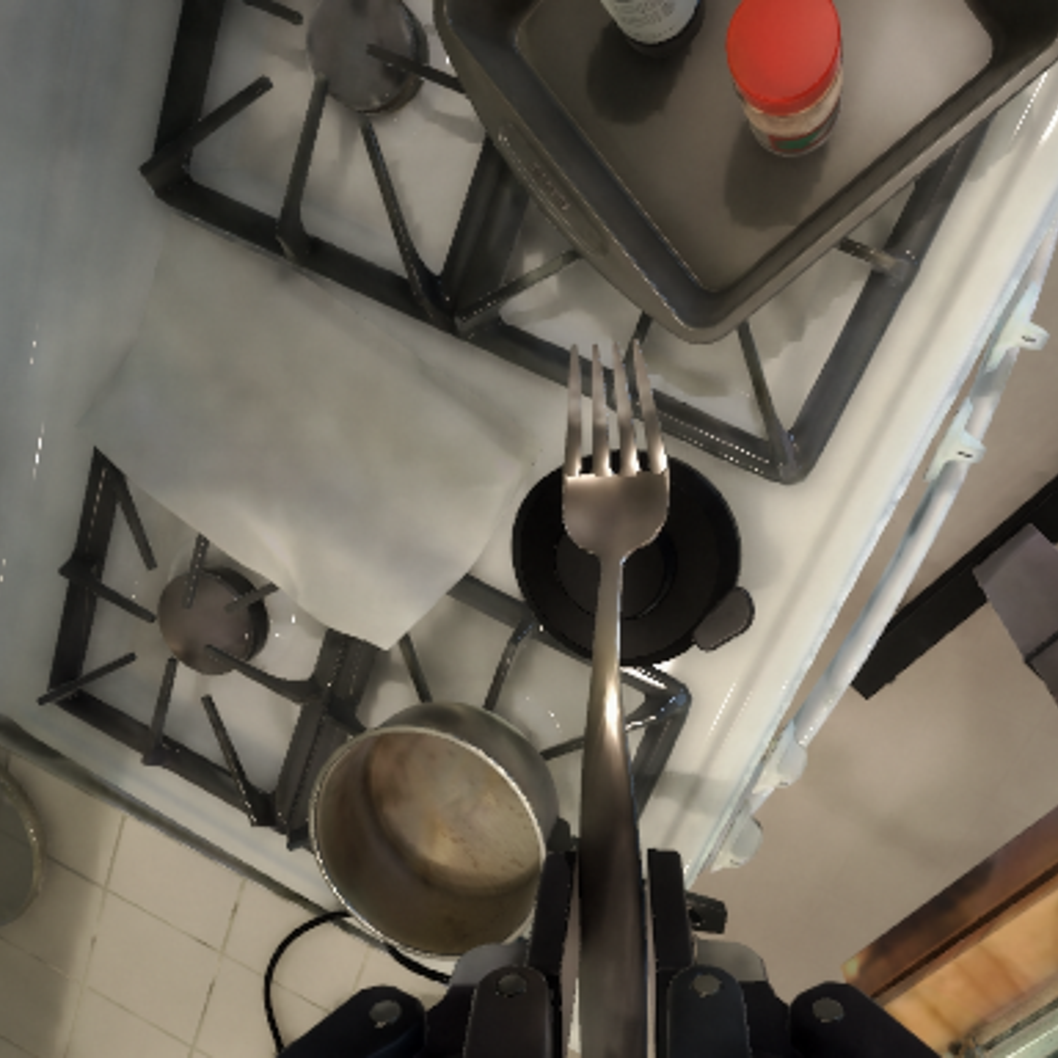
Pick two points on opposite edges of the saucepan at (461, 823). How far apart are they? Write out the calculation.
True span ~ 16.0 cm
Edge pixels: (322, 873), (555, 790)
Span in the image = sqrt((555 - 322)**2 + (873 - 790)**2) = 247 px
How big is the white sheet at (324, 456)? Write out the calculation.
True span ~ 28.2 cm
Edge pixels: (141, 329), (475, 561)
Span in the image = sqrt((475 - 141)**2 + (561 - 329)**2) = 407 px
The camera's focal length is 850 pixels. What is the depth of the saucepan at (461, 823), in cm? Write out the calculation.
Distance from the camera = focal length * true span / span in the image = 850 * 16.0 / 247 = 55.1 cm
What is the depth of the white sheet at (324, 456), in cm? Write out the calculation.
Distance from the camera = focal length * true span / span in the image = 850 * 28.2 / 407 = 58.9 cm
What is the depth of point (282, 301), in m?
0.551
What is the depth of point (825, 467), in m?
0.494
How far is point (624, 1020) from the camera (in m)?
0.175
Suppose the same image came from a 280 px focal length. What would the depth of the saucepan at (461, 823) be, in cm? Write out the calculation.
Distance from the camera = focal length * true span / span in the image = 280 * 16.0 / 247 = 18.1 cm
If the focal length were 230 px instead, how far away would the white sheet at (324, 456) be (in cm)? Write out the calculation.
Distance from the camera = focal length * true span / span in the image = 230 * 28.2 / 407 = 15.9 cm
